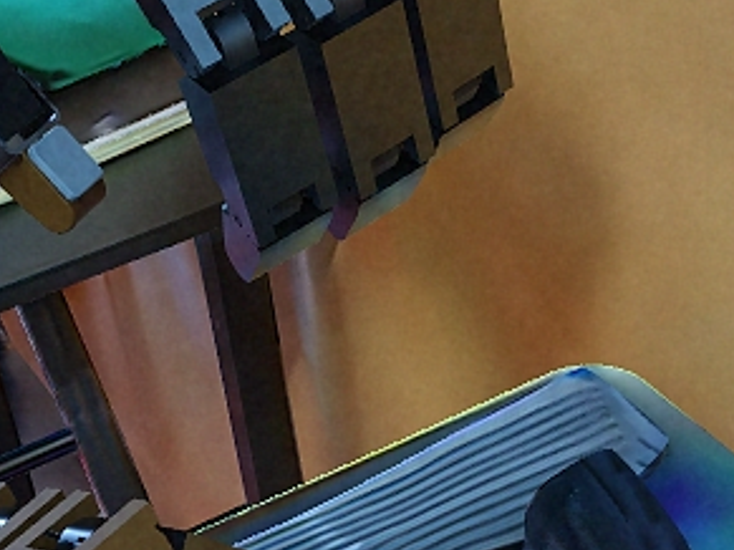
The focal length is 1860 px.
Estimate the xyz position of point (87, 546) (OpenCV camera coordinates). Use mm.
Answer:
(-68, 66, 454)

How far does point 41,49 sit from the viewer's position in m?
1.186

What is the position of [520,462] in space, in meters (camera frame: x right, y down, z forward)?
(0.064, 0.078, 0.770)

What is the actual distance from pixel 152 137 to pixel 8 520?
0.615 metres

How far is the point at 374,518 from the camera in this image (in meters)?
0.752

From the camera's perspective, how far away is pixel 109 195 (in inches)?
40.92

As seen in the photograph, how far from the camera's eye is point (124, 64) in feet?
3.854

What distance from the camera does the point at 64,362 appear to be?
3.661 ft

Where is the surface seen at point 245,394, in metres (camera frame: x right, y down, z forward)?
(-0.072, 0.071, 1.100)

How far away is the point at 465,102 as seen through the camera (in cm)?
63.1

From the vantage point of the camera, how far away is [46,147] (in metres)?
0.657

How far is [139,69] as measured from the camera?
3.826 ft

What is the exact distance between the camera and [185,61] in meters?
0.558
